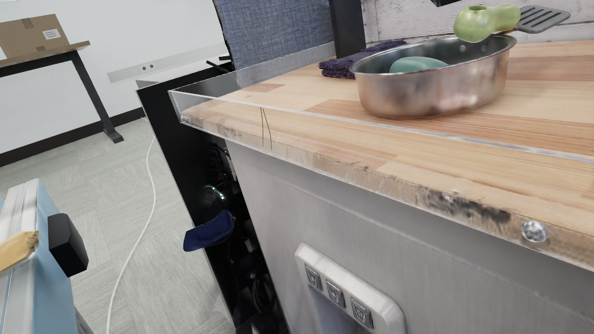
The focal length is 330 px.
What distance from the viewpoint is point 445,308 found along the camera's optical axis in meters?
0.19

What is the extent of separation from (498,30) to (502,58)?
48 millimetres

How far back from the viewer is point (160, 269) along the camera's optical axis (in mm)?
995

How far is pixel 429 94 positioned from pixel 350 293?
0.496ft

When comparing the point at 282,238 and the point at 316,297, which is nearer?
the point at 316,297

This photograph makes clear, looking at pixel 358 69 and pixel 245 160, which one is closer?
pixel 358 69

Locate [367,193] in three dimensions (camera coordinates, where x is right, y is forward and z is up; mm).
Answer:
(42, 198, -16)

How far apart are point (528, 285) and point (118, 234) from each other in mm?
1361

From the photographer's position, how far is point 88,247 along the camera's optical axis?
1.21 m

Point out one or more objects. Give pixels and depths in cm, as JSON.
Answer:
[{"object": "silver metal pan", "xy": [441, 92], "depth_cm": 18.2}]

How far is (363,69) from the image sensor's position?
24.7cm

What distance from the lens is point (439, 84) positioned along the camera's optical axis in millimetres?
180

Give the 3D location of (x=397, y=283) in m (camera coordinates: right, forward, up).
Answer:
(0.064, 0.213, -0.074)

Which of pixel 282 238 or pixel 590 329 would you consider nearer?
pixel 590 329

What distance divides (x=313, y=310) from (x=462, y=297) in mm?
188

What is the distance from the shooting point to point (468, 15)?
0.20m

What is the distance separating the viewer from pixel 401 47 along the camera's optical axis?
25.8cm

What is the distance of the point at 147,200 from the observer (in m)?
1.46
